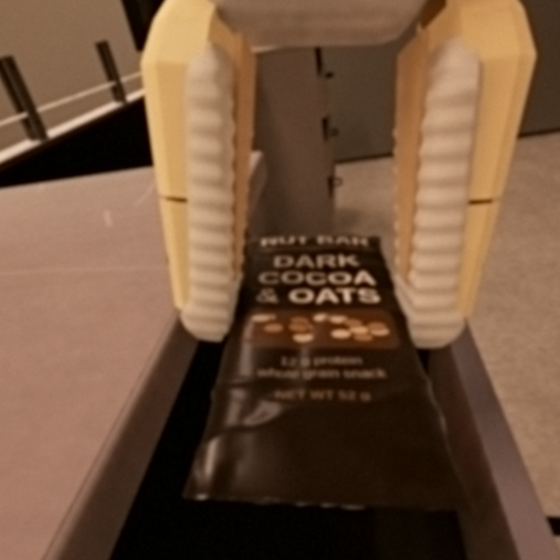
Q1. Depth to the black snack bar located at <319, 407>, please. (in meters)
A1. About 0.102m

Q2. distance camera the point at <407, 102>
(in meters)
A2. About 0.127m

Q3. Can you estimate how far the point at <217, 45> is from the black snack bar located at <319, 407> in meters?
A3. About 0.091m

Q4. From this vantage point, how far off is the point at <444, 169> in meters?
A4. About 0.110m

